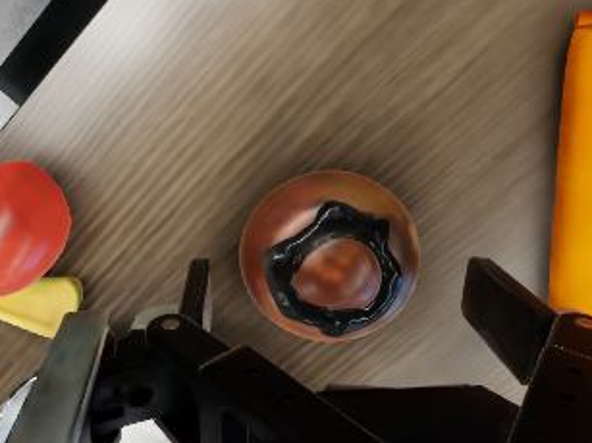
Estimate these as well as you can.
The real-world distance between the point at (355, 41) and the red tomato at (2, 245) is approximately 5 inches.
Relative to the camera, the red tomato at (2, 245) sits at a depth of 5 inches.
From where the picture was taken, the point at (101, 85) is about 6 inches away.
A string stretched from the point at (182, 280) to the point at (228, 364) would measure 4 inches.
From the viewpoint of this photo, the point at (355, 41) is 6 inches away.
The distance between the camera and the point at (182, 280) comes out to 7 inches.
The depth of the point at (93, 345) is 4 inches.
